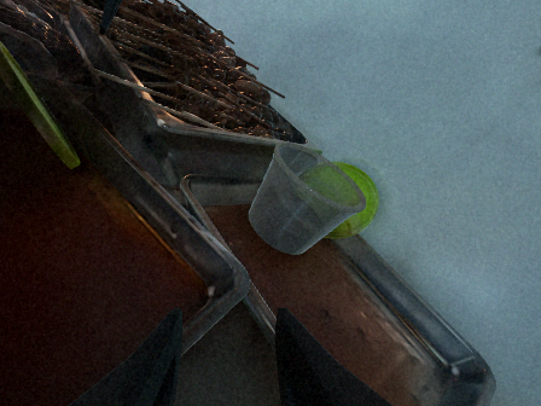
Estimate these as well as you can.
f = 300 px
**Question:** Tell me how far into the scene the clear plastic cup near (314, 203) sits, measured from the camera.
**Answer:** Its depth is about 35.1 cm.

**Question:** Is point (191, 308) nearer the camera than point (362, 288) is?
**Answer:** Yes

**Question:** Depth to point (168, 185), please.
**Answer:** The depth is 37.6 cm.

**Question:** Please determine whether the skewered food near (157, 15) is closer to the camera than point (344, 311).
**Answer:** No

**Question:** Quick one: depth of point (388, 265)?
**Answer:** I'd say 46.6 cm.

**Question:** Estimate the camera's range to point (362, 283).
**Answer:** Point (362, 283) sits about 46.0 cm away.

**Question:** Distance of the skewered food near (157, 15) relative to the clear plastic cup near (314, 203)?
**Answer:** That's roughly 41.4 cm.

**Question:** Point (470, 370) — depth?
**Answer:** Maybe 39.7 cm.

